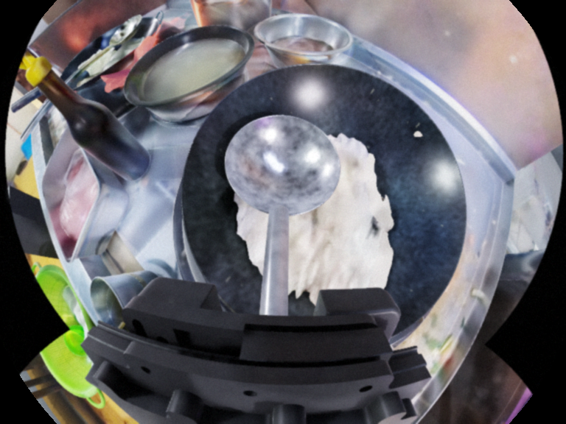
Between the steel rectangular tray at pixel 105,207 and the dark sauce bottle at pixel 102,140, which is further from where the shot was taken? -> steel rectangular tray
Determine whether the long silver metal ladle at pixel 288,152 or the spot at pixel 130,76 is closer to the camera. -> long silver metal ladle at pixel 288,152
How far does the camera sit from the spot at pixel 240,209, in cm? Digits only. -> 25.9
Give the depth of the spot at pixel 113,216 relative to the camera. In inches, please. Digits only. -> 11.3
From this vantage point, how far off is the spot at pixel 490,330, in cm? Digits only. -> 32.7
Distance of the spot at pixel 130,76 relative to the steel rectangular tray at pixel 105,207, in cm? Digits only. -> 28.8
